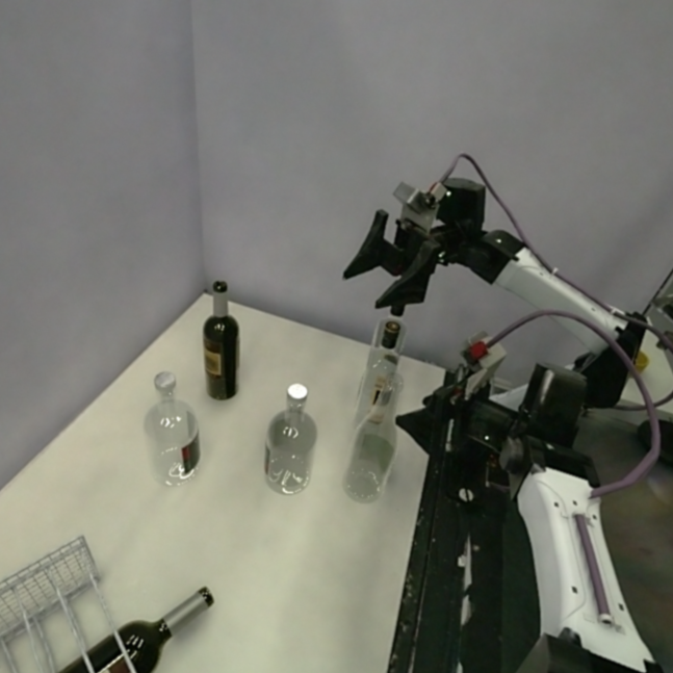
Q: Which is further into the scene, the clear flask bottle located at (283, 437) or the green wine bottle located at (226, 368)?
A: the green wine bottle
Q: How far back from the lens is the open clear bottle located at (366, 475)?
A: 82.3 cm
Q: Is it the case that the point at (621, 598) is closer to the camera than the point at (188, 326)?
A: yes
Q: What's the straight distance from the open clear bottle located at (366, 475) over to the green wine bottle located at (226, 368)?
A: 36.1 cm
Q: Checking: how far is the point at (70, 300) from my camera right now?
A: 83.1 cm
